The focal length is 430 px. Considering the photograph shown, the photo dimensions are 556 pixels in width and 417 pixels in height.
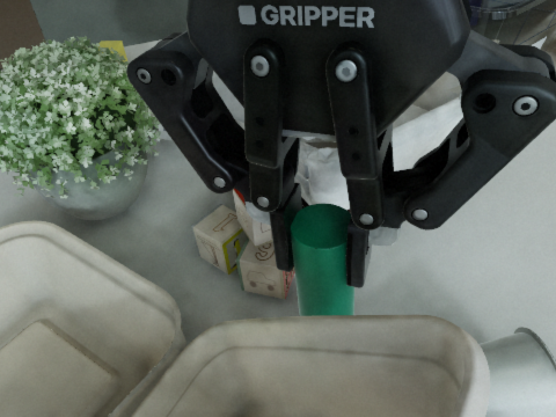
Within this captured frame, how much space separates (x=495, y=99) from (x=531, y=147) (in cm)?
31.9

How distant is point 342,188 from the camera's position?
0.25 metres

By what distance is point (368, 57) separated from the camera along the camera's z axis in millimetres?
115

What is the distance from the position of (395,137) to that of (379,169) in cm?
12.4

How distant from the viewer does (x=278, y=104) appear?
5.19 inches

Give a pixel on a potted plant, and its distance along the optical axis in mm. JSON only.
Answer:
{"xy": [90, 116], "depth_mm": 283}

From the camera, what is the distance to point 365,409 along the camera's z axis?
135 millimetres

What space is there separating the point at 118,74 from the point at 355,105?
0.789 feet

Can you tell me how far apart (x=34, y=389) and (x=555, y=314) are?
0.991ft

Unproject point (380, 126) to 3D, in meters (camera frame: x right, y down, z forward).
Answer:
(0.032, -0.025, 0.131)

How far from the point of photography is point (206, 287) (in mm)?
286

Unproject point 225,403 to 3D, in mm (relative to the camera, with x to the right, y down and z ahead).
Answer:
(-23, 86, 187)

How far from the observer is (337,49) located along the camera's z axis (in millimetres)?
114

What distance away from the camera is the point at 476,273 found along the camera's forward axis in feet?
0.92

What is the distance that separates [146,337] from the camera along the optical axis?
9.37 inches

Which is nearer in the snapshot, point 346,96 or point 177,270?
point 346,96

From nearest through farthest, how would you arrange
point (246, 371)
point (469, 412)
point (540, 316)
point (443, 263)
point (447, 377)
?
point (469, 412) → point (447, 377) → point (246, 371) → point (540, 316) → point (443, 263)

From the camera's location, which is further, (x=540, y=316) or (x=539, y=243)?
(x=539, y=243)
